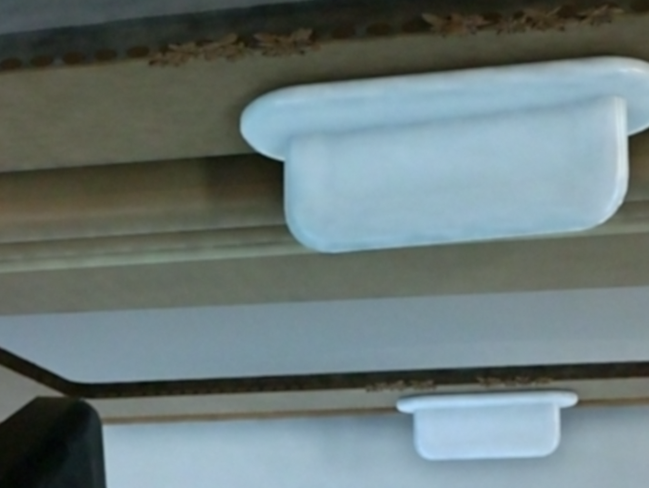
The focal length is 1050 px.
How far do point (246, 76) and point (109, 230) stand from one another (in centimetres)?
3.4

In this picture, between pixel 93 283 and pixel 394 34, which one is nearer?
pixel 394 34

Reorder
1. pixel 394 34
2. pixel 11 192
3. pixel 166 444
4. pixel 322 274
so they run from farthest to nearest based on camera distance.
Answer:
pixel 166 444 → pixel 322 274 → pixel 11 192 → pixel 394 34

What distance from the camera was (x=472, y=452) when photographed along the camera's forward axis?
22.6 centimetres

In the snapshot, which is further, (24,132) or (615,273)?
(615,273)

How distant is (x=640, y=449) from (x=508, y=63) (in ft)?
0.569

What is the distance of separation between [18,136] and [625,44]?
0.190 ft

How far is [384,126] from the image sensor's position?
3.73 inches

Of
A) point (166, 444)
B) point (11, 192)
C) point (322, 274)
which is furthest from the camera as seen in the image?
point (166, 444)

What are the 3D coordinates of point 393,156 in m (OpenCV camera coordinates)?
(0.006, -0.008, 0.095)

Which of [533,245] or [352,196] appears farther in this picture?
[533,245]

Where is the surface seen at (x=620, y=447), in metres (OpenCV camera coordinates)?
(0.069, 0.047, 0.243)

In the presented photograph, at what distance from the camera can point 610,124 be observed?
0.089 meters

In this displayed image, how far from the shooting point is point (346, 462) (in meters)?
0.252

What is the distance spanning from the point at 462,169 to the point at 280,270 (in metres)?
0.049

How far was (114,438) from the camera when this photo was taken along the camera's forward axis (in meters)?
0.264

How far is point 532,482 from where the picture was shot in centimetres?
24.4

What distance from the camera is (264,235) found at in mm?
121

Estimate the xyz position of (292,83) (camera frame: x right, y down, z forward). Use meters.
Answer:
(-0.003, -0.014, 0.094)

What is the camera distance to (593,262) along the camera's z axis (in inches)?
5.29

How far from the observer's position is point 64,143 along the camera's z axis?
105 mm

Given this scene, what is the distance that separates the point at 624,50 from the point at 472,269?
0.174ft
